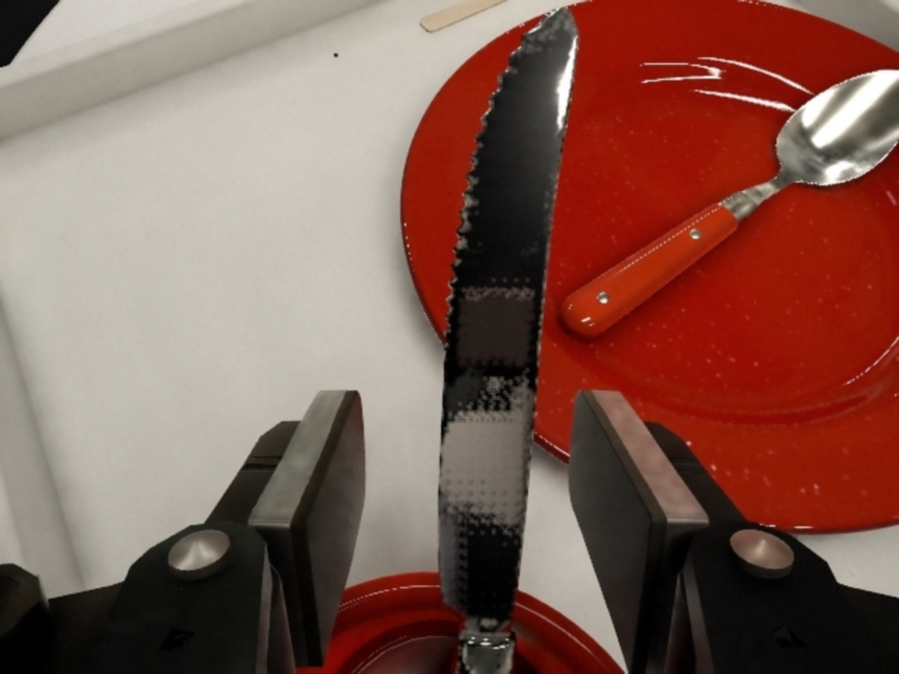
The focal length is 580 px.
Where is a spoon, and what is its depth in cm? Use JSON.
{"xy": [846, 115], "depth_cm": 26.3}
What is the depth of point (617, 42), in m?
0.281
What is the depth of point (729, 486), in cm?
18.2
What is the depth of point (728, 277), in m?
0.236
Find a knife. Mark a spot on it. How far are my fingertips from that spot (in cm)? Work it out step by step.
Where the fingertips would meet: pixel (465, 440), depth: about 10.1 cm
Knife: pixel (499, 405), depth: about 10.0 cm
Forward = object depth - fingertip depth = 10.0 - 10.1 = -0.1 cm
Right of the fingertips: about 0.6 cm
Down from the fingertips: about -0.6 cm
Straight-line distance = sqrt(forward^2 + right^2 + down^2) = sqrt((-0.1)^2 + 0.6^2 + (-0.6)^2) = 0.9 cm
